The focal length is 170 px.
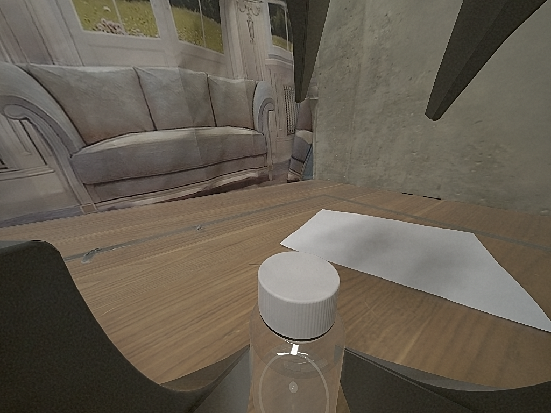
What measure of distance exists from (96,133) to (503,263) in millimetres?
844

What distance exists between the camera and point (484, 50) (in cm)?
6.3

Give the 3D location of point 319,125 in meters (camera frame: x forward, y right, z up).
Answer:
(0.854, 0.220, 0.401)

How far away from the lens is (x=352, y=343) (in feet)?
0.478

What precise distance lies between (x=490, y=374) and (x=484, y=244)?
254 millimetres

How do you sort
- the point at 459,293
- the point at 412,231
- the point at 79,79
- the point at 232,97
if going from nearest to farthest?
the point at 459,293
the point at 412,231
the point at 79,79
the point at 232,97

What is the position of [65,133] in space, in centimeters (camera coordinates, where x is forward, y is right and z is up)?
(41.6, -50.5, 17.7)

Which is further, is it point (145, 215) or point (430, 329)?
point (145, 215)

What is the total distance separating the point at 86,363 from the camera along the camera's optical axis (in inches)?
0.60

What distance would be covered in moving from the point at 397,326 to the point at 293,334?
0.153 meters

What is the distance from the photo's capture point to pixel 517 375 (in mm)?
123

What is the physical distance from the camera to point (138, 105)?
0.462 meters

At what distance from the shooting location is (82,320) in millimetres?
15

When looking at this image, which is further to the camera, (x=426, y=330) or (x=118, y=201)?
(x=118, y=201)

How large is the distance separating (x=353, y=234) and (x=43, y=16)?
2.551 feet

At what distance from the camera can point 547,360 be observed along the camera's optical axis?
13.1 cm

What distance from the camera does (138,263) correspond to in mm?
257

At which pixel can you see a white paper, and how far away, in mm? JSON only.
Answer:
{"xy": [347, 237], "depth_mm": 310}
